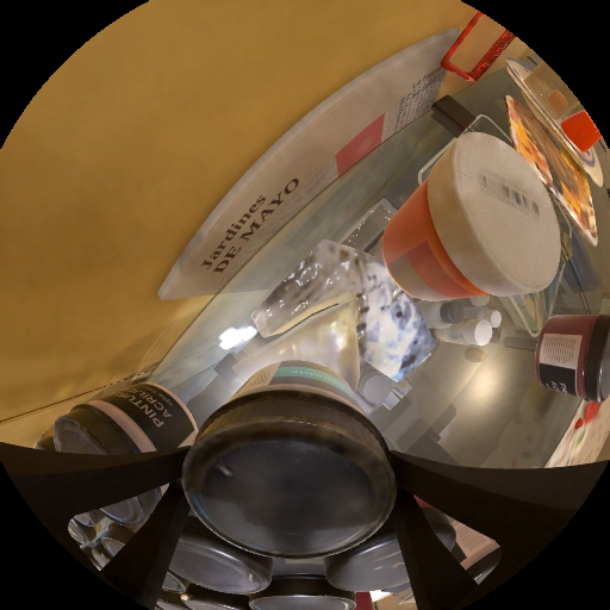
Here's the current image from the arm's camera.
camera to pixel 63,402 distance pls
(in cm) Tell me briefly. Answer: The z-distance from the camera to pixel 63,402 is 8.4 centimeters.
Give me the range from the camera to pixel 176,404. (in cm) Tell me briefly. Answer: Measured from the camera, pixel 176,404 is 12.2 centimeters away.
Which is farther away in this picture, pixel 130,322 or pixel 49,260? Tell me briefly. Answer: Of the pair pixel 130,322 and pixel 49,260, the one farther out is pixel 130,322.
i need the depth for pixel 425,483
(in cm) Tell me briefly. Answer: The estimated depth of pixel 425,483 from the camera is 4.1 centimeters.
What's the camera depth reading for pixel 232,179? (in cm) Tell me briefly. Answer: Looking through the camera, pixel 232,179 is about 9.8 centimeters away.
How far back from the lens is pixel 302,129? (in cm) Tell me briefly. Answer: From where the picture was taken, pixel 302,129 is about 9.4 centimeters away.
